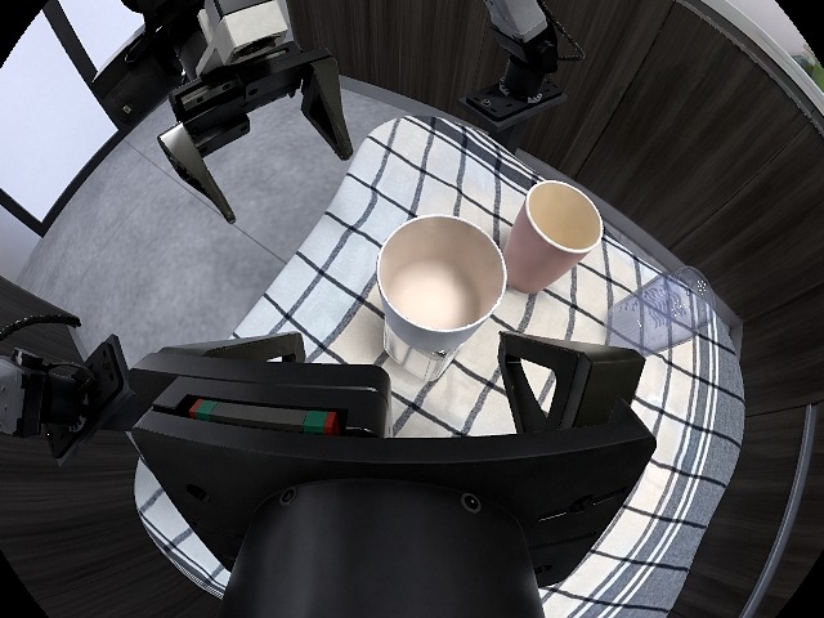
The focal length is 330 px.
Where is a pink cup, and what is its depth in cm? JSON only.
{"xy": [528, 274], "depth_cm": 29.1}
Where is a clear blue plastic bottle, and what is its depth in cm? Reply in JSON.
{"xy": [674, 299], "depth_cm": 21.6}
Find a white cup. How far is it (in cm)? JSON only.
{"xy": [413, 269], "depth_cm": 22.9}
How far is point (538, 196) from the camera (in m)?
0.27
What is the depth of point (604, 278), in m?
0.35
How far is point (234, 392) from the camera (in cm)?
5.6
